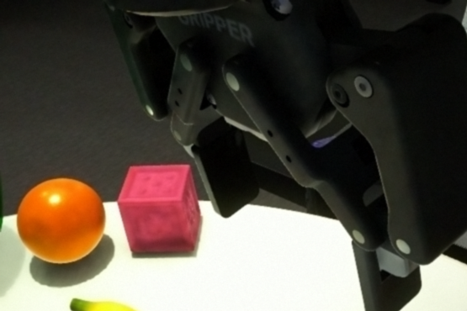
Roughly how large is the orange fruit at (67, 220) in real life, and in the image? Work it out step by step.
Actual span ≈ 7.0 cm
Edges: (16, 220), (105, 220)
Apparent span = 105 − 16 = 89 px
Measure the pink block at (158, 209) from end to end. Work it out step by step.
Actual span ≈ 7.6 cm
Edges: (158, 165), (159, 251)
Apparent span = √((159 − 158)² + (251 − 165)²) = 86 px
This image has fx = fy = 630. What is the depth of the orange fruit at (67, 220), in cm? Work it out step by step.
Depth = focal length × actual span / apparent span = 630 × 7.0 / 89 = 49.6 cm
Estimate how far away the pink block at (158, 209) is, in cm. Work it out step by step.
Depth = focal length × actual span / apparent span = 630 × 7.6 / 86 = 55.7 cm
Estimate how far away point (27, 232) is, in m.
0.508
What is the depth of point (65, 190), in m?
0.515
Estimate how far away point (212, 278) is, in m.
0.522
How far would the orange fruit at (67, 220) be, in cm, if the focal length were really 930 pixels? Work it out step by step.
Depth = focal length × actual span / apparent span = 930 × 7.0 / 89 = 73.1 cm
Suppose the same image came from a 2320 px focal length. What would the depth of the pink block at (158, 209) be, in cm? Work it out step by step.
Depth = focal length × actual span / apparent span = 2320 × 7.6 / 86 = 205.0 cm
